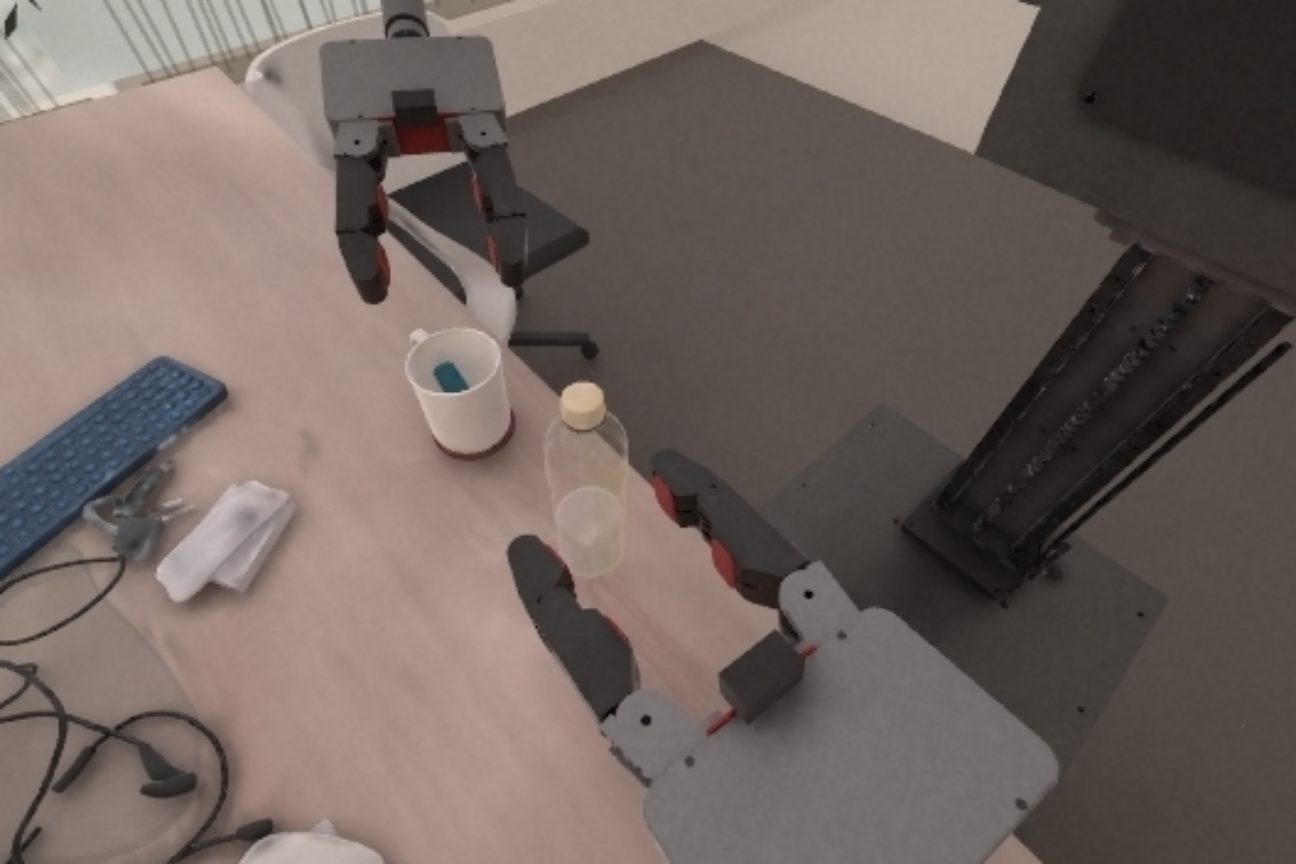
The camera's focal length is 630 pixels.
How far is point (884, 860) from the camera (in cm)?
27.7
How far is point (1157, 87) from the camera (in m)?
0.326
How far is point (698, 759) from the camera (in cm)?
31.8
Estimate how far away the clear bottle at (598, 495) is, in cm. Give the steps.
True size: about 5.7 cm
Edges: (552, 495), (625, 495)
Apparent size = 625 - 552 = 73 px
Distance from the camera = focal length * true size / apparent size = 630 * 5.7 / 73 = 49.2 cm
